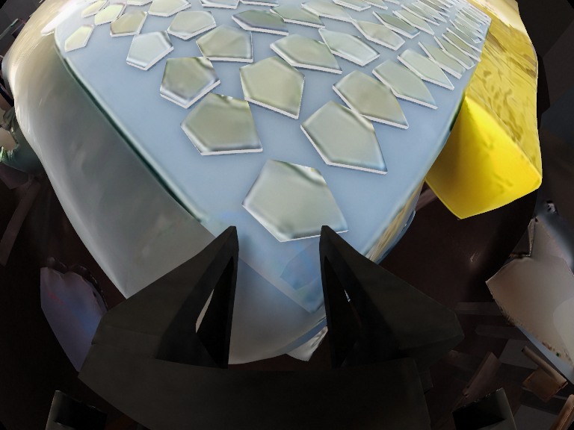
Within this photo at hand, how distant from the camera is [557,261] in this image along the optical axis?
0.395 meters

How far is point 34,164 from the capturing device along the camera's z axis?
0.893 meters

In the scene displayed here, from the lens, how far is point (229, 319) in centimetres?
9.5

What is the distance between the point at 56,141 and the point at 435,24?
1.472 ft

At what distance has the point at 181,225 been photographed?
5.18 inches

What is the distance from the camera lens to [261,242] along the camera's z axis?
5.00 inches

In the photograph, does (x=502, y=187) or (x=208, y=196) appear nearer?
(x=208, y=196)

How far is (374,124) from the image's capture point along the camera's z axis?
0.146 metres

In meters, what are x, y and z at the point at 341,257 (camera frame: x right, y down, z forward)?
(0.018, 0.014, 0.079)

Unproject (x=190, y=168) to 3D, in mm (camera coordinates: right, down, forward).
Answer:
(-58, -28, 137)

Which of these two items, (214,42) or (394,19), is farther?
(394,19)

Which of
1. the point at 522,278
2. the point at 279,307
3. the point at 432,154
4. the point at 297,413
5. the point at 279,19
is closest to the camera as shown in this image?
the point at 297,413

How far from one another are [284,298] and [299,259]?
0.022m

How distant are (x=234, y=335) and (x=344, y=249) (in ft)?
0.262

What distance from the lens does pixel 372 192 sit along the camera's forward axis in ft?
0.444

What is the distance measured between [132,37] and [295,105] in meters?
0.187

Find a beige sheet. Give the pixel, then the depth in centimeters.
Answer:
(536,281), 45.1 centimeters

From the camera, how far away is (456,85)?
168 millimetres
